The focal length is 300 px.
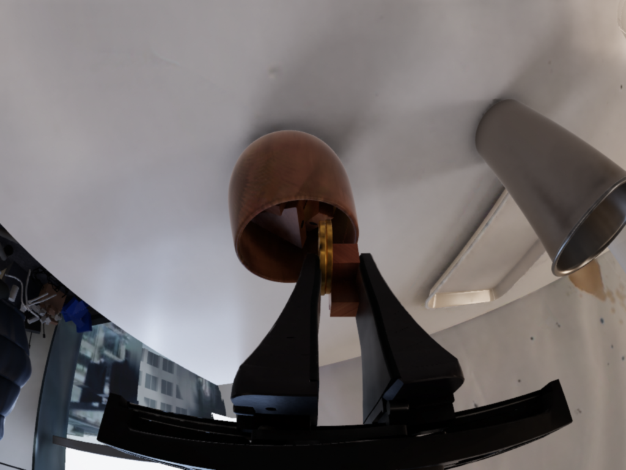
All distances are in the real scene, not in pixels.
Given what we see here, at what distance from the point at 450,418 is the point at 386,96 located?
0.186 m

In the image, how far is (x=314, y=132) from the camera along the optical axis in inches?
7.70

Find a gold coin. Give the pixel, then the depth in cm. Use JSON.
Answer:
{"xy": [328, 236], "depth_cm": 12.4}

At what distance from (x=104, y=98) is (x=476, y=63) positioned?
0.256 m

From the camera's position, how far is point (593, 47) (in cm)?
14.8

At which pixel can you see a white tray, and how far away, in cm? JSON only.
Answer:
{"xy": [493, 248], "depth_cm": 33.5}

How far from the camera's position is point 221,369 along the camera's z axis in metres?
0.477

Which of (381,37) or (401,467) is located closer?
(401,467)

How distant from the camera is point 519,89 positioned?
184 mm

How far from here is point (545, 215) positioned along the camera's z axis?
0.142 m

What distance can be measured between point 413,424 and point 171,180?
0.688 ft

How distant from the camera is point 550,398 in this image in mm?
72

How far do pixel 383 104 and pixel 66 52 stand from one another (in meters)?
0.215

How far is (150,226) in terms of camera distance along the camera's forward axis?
22.8 cm

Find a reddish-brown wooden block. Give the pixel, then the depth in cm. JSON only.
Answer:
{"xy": [343, 291], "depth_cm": 12.8}

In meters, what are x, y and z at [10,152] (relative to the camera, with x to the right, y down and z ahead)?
(-0.241, -0.066, 0.143)

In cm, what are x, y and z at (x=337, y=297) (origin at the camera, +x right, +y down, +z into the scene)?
(1.1, 2.7, 12.6)

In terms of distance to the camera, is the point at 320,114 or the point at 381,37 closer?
the point at 381,37

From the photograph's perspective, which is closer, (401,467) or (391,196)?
(401,467)

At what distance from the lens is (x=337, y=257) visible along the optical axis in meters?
0.127

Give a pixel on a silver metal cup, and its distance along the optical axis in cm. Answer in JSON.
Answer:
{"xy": [561, 199], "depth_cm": 12.8}
